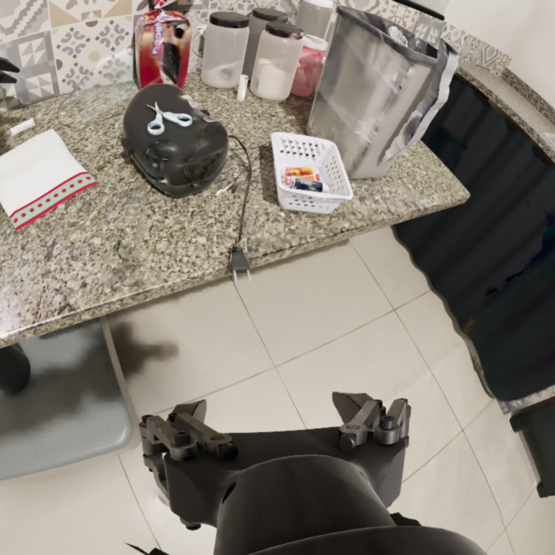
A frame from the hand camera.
Compute the distance from the fingertips to the surface at (170, 158). Answer: 34.2 cm
The black sandwich maker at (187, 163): still ahead of the fingertips after they advance 10 cm in the direction they face? Yes or no? Answer: yes
How much should the end effector move right or left, up or down, and forward or back to get to the white plastic basket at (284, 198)? Answer: right 3.9 cm, up 22.2 cm and forward 23.6 cm
